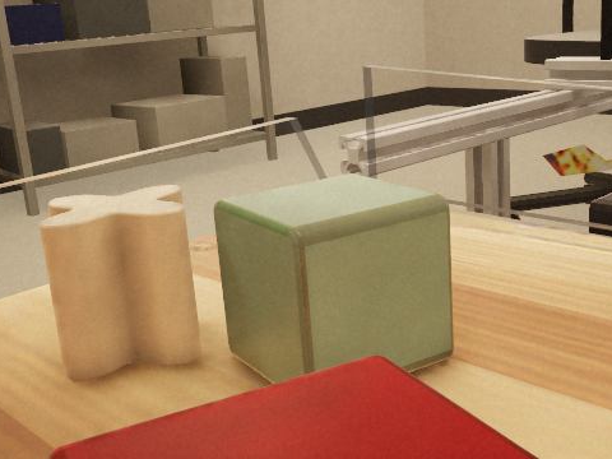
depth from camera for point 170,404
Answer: Maybe 13.3 cm.
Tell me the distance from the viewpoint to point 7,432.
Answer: 12.9 cm or so.
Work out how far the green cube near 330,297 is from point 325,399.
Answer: It's about 5.6 cm.
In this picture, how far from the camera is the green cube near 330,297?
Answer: The depth is 12.3 cm.
